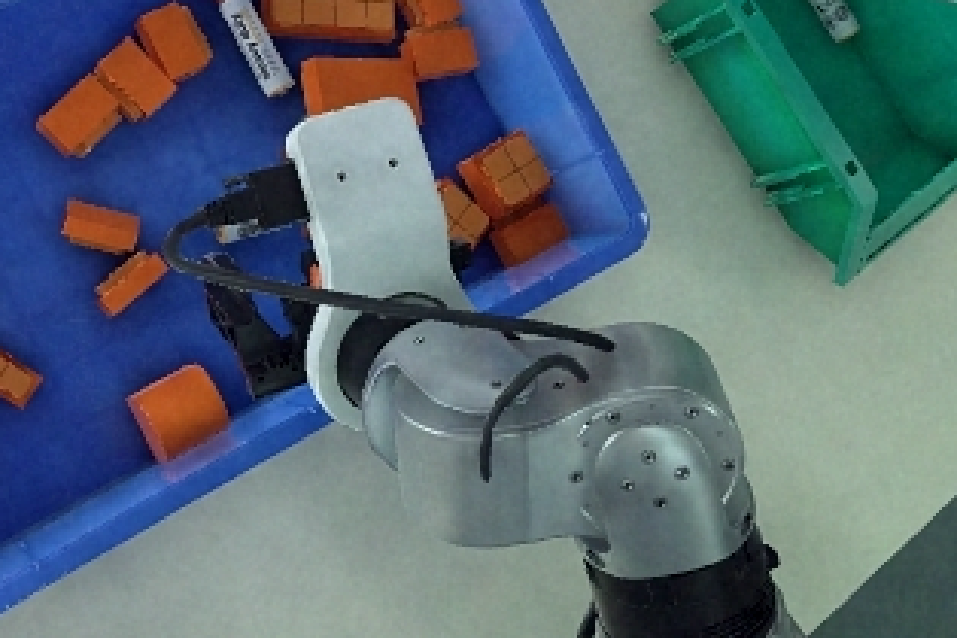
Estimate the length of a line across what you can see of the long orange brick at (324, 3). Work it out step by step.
Physical size ≈ 6.4 cm
Edges: (261, 0), (394, 8)
Size in the image = sqrt((394 - 261)^2 + (8 - 0)^2) = 133 px
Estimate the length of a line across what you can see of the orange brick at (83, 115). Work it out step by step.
Physical size ≈ 3.4 cm
Edges: (54, 145), (108, 91)
Size in the image = sqrt((108 - 54)^2 + (145 - 91)^2) = 76 px
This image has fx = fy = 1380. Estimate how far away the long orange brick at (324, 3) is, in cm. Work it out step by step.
Distance from the camera = focal length * physical size / size in the image = 1380 * 6.4 / 133 = 66.4 cm
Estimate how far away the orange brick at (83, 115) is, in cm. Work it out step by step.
Distance from the camera = focal length * physical size / size in the image = 1380 * 3.4 / 76 = 61.7 cm
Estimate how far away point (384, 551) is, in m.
0.644
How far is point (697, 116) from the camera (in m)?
0.724
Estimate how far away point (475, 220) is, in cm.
66.1
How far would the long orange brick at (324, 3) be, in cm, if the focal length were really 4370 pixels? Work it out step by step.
Distance from the camera = focal length * physical size / size in the image = 4370 * 6.4 / 133 = 210.3 cm
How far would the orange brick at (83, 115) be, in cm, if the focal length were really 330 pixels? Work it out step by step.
Distance from the camera = focal length * physical size / size in the image = 330 * 3.4 / 76 = 14.8 cm
